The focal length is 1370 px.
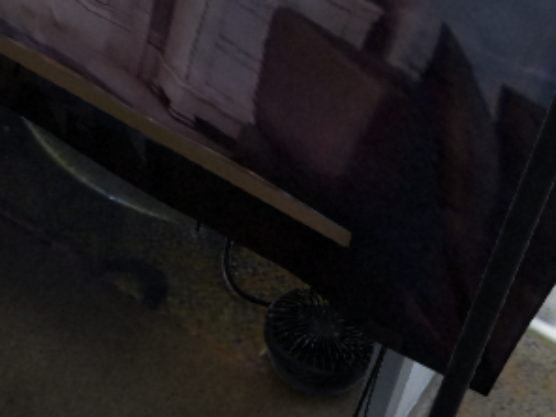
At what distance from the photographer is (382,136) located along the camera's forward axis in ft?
4.339

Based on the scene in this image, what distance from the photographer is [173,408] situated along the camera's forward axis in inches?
89.79

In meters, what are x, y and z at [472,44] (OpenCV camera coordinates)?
(0.171, -0.144, 1.206)

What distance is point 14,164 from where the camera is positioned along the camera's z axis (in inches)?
102.56

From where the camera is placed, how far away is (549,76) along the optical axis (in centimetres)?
118.1

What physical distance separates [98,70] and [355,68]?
0.341 m

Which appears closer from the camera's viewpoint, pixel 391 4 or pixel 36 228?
pixel 391 4

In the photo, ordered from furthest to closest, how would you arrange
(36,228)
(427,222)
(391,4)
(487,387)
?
(36,228) → (487,387) → (427,222) → (391,4)

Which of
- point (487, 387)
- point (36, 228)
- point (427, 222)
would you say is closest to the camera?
point (427, 222)

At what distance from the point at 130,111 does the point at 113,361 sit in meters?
0.912

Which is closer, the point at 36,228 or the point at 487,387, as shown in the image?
the point at 487,387

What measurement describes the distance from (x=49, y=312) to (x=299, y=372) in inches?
17.99

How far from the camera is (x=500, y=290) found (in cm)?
120.4

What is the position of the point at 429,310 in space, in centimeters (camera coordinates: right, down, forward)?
(15.9, 10.8, 143.8)

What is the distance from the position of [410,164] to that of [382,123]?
4.9 cm

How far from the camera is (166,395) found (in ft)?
7.534

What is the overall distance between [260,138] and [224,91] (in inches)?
2.42

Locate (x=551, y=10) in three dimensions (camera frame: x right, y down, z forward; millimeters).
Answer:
(227, -164, 1140)

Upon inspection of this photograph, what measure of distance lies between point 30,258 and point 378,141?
4.135 ft

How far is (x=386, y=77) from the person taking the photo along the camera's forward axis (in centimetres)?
128.6

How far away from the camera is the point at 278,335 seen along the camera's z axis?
234.6cm

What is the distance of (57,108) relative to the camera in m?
1.581

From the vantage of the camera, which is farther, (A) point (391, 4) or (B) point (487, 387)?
(B) point (487, 387)
